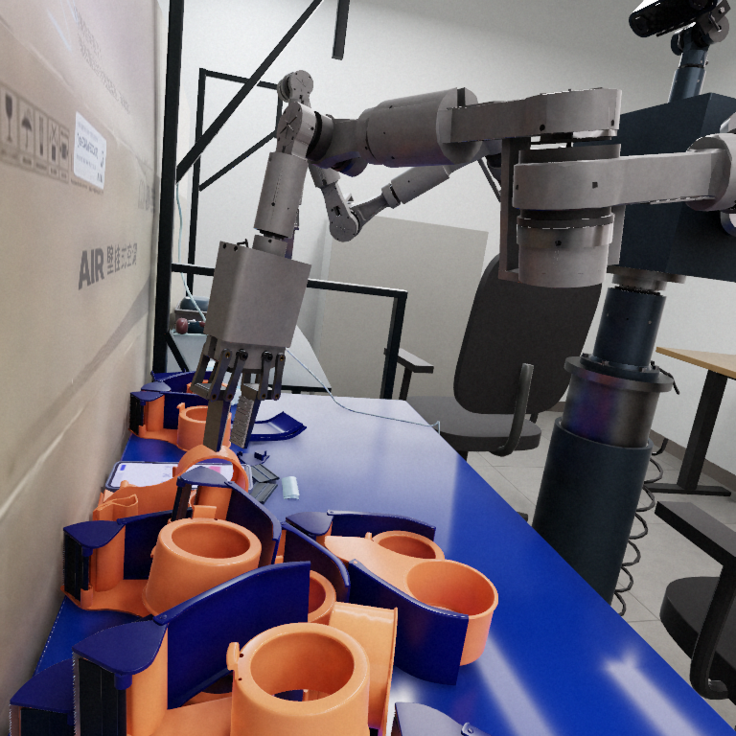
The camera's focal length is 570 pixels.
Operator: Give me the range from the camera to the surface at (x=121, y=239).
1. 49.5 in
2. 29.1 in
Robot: 2. 29.1 in
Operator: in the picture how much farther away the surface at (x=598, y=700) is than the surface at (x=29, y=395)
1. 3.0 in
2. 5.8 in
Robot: 1. 3.0 in
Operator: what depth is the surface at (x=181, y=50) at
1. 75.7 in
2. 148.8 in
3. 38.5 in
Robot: 3. 38.5 in
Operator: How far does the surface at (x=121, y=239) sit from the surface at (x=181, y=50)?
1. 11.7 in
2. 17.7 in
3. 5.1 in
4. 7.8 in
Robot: 2. 17.7 in
